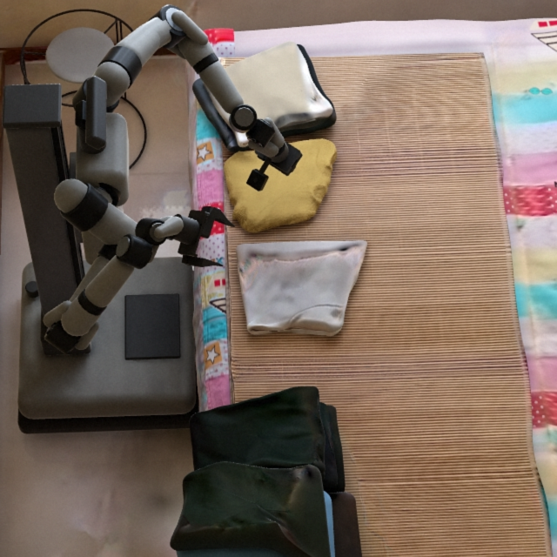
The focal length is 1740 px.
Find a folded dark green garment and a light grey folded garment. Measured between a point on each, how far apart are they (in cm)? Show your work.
Folded dark green garment: pixel (229, 489), depth ≈ 389.1 cm
Light grey folded garment: pixel (285, 285), depth ≈ 436.0 cm
Gap in the image plane ≈ 47.3 cm
Depth gap = 436.0 - 389.1 = 46.9 cm
Straight-line distance = √(gap in the image plane² + depth gap²) = √(47.3² + 46.9²) = 66.6 cm
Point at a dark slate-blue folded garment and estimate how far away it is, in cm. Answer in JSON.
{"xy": [228, 140], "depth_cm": 454.9}
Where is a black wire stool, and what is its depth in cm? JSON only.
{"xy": [105, 13], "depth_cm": 503.1}
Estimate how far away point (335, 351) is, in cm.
431.8
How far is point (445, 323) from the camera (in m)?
4.36
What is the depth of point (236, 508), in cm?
385.0
